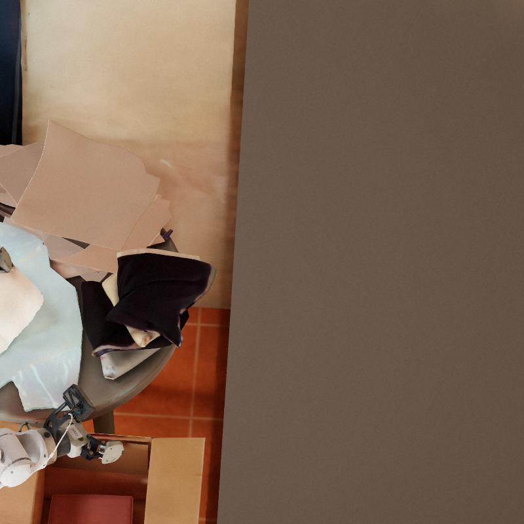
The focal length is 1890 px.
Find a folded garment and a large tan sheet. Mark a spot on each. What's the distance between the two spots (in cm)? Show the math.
Folded garment: pixel (121, 255), depth ≈ 425.4 cm
Large tan sheet: pixel (79, 181), depth ≈ 451.7 cm
Offset in the image plane ≈ 20.5 cm
Depth offset = 451.7 − 425.4 = 26.3 cm
Distance = √(offset in the image plane² + depth offset²) = √(20.5² + 26.3²) = 33.3 cm
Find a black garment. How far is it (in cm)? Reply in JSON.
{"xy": [161, 304], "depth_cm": 413.3}
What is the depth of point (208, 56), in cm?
437.1
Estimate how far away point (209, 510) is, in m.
4.791
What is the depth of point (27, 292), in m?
4.246
